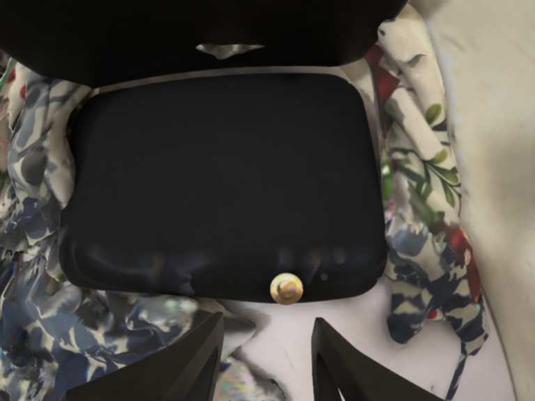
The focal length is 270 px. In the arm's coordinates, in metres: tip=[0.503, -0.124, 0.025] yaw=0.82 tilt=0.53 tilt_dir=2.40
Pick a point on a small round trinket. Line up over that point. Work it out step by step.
Small round trinket: pixel (281, 292)
Spot straight below the gripper: (268, 307)
Error right in the picture ≈ 0.006 m
Error up in the picture ≈ 0.013 m
Picture right, in the arm's axes = (cos(yaw), sin(yaw)) = (cos(0.82), sin(0.82)) = (0.682, 0.731)
Picture up, in the arm's axes = (-sin(yaw), cos(yaw)) = (-0.731, 0.682)
Move = error right × picture right + error up × picture up = 0.006 × (0.682, 0.731) + 0.013 × (-0.731, 0.682) = (-0.005, 0.013) m
Target = tip + move = (0.503, -0.124) + (-0.005, 0.013) = (0.498, -0.111) m
Distance to move = √((-0.005)² + 0.013²) = 0.014 m
Lined up before moving (within 0.02 m)? 0.014 < 0.02, so yes
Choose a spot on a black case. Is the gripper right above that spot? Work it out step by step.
Black case: pixel (150, 159)
Spot straight below the gripper: (268, 307)
Error right in the picture ≈ -0.085 m
Error up in the picture ≈ 0.089 m
Picture right, in the arm's axes = (cos(yaw), sin(yaw)) = (cos(0.82), sin(0.82)) = (0.682, 0.731)
Picture up, in the arm's axes = (-sin(yaw), cos(yaw)) = (-0.731, 0.682)
Move = error right × picture right + error up × picture up = -0.085 × (0.682, 0.731) + 0.089 × (-0.731, 0.682) = (-0.123, -0.001) m
Target = tip + move = (0.503, -0.124) + (-0.123, -0.001) = (0.380, -0.125) m
Distance to move = √((-0.123)² + (-0.001)²) = 0.123 m
Lined up (within 0.02 m)? 0.123 ≥ 0.02, so no
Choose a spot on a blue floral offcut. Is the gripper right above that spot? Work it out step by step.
Blue floral offcut: pixel (418, 265)
Spot straight below the gripper: (268, 307)
Error right in the picture ≈ 0.094 m
Error up in the picture ≈ 0.029 m
Picture right, in the arm's axes = (cos(yaw), sin(yaw)) = (cos(0.82), sin(0.82)) = (0.682, 0.731)
Picture up, in the arm's axes = (-sin(yaw), cos(yaw)) = (-0.731, 0.682)
Move = error right × picture right + error up × picture up = 0.094 × (0.682, 0.731) + 0.029 × (-0.731, 0.682) = (0.043, 0.088) m
Target = tip + move = (0.503, -0.124) + (0.043, 0.088) = (0.546, -0.036) m
Distance to move = √(0.043² + 0.088²) = 0.098 m
Lined up (within 0.02 m)? 0.098 ≥ 0.02, so no
